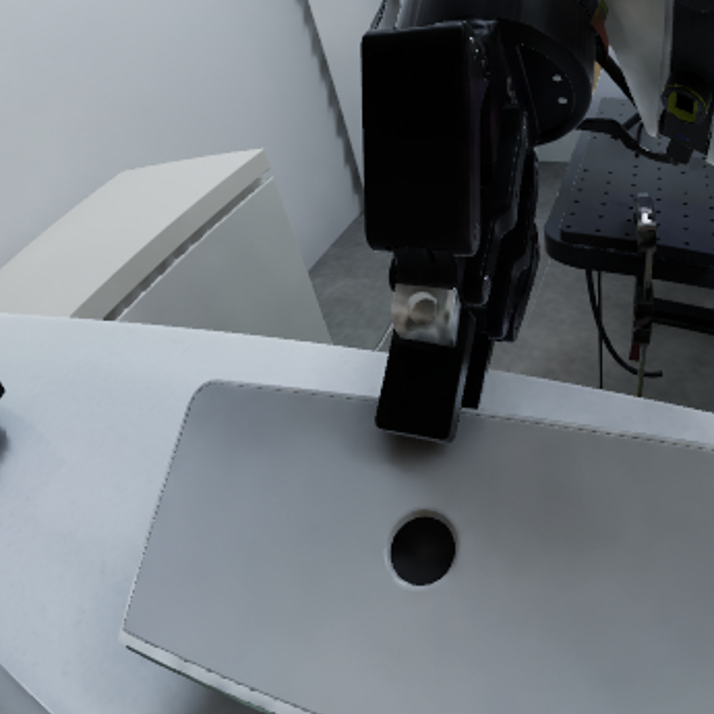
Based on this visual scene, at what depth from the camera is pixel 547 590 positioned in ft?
0.414

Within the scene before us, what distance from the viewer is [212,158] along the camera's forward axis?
1.162m

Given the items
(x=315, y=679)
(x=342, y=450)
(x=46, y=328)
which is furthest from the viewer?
(x=46, y=328)

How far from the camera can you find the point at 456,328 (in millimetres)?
150

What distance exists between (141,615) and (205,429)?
0.218ft

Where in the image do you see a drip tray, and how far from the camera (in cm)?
(462, 605), 13.2 cm

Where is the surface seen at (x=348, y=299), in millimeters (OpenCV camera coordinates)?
(-27, -198, 1935)

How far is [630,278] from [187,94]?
1.461 metres

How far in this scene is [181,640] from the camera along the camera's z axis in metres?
0.153

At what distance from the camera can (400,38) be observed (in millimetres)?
123

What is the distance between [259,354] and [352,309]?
1.548 m

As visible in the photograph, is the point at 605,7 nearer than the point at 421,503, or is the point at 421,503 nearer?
the point at 421,503

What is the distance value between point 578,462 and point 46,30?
4.762 feet

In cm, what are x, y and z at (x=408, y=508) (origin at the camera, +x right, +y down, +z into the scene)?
(1.4, 4.0, 14.8)

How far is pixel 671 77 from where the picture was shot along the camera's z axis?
0.186 meters

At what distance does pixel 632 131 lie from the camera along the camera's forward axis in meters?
0.702

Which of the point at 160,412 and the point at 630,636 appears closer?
the point at 630,636

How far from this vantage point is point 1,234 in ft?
3.490
